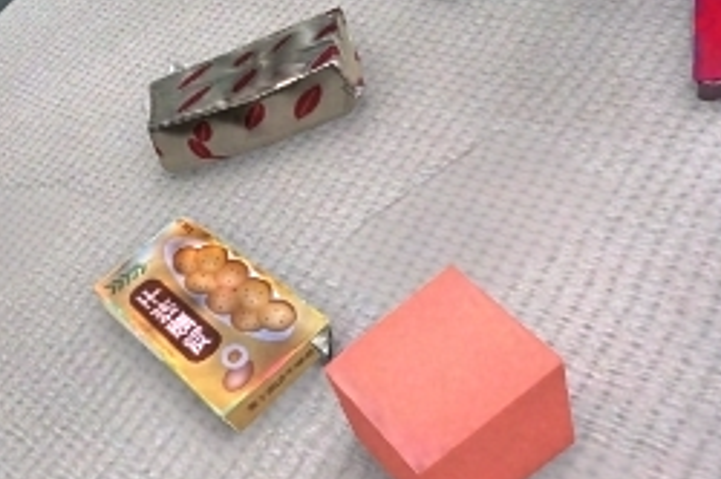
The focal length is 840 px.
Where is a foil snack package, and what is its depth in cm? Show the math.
Location: (191, 128)
Edges: (148, 132), (357, 56)
Size in the image = √((357 − 148)² + (132 − 56)²) = 222 px
Physical size ≈ 15.1 cm
Distance = focal length × physical size / size in the image = 840 × 15.1 / 222 = 57.1 cm
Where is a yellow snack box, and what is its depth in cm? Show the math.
Location: (220, 292)
Edges: (170, 367), (262, 269)
Size in the image = √((262 − 170)² + (367 − 269)²) = 134 px
Physical size ≈ 7.7 cm
Distance = focal length × physical size / size in the image = 840 × 7.7 / 134 = 48.3 cm
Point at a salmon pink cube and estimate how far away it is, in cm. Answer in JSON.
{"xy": [497, 411], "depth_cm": 32.4}
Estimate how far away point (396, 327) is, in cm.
36.4
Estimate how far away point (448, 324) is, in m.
0.35
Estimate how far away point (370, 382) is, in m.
0.35
